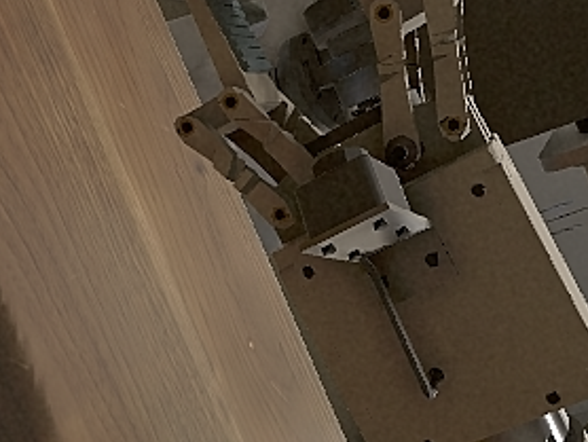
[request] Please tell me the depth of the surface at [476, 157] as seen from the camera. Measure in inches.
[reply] 6.6
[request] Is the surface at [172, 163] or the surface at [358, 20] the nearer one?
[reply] surface at [172, 163]
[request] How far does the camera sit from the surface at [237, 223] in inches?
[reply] 17.3
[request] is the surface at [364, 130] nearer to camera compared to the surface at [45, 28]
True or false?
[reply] true
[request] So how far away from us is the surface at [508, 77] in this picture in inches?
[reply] 20.4
